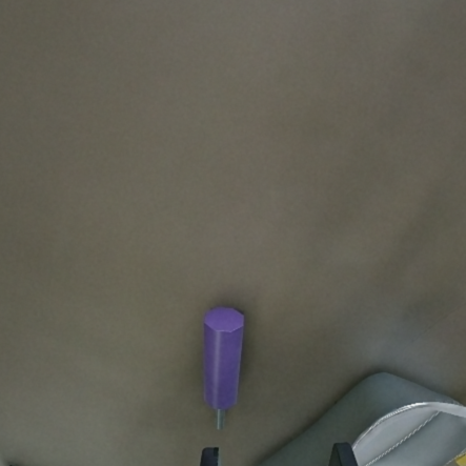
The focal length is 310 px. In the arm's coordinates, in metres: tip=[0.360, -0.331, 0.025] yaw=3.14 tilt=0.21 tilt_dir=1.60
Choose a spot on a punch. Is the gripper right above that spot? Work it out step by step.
Punch: pixel (220, 385)
Where the gripper would land: (267, 341)
Error right in the picture ≈ -0.027 m
Error up in the picture ≈ -0.015 m
Picture right, in the arm's axes = (cos(yaw), sin(yaw)) = (cos(3.14), sin(3.14)) = (-1.000, 0.002)
Picture up, in the arm's axes = (-sin(yaw), cos(yaw)) = (-0.002, -1.000)
Move = error right × picture right + error up × picture up = -0.027 × (-1.000, 0.002) + (-0.015) × (-0.002, -1.000) = (0.027, 0.015) m
New position = tip + move = (0.360, -0.331) + (0.027, 0.015) = (0.387, -0.316) m
Distance to move = √(0.027² + 0.015²) = 0.031 m
Lined up (within 0.02 m)? 0.031 ≥ 0.02, so no
